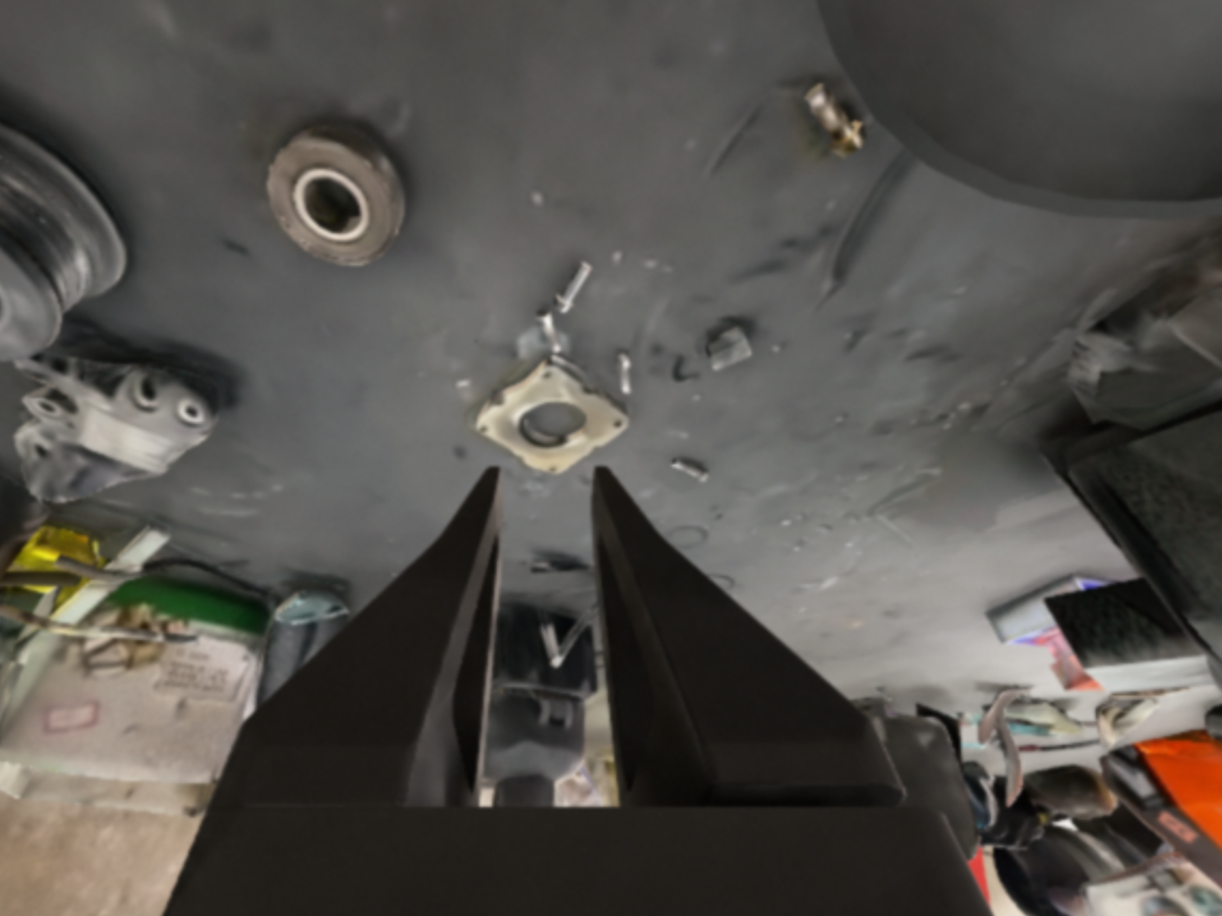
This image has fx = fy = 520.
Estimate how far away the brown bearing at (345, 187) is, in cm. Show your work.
True size ≈ 3.6 cm
Endpoints: (293, 240), (380, 153)
Size in the image = sqrt((380 - 293)^2 + (240 - 153)^2) = 123 px
Depth = focal length * true size / size in the image = 520 * 3.6 / 123 = 15.2 cm
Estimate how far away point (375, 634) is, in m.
0.067
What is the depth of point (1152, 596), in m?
0.172
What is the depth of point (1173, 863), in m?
0.579
